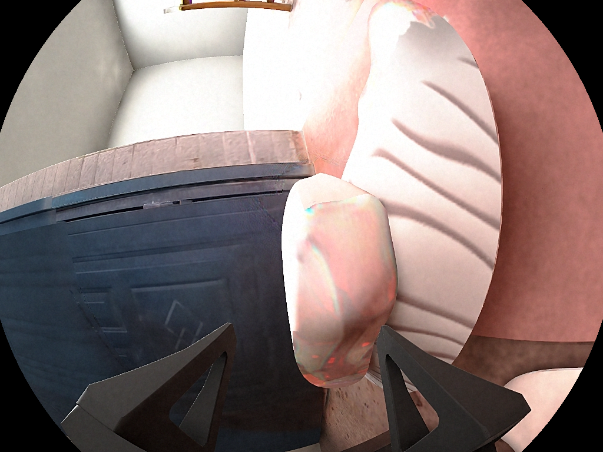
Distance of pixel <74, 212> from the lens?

The camera is 344 millimeters from pixel <74, 212>.

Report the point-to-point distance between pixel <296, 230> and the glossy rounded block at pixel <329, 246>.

roughly 27 millimeters

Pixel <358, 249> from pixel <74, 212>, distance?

Around 666 millimeters.

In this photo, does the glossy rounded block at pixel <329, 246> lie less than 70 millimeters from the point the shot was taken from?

No.

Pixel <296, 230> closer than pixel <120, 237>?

Yes.

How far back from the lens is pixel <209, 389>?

Pixel <209, 389> sits about 71 millimeters away.

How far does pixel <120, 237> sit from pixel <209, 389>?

roughly 462 millimeters

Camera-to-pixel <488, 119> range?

I'd estimate 77 millimeters.

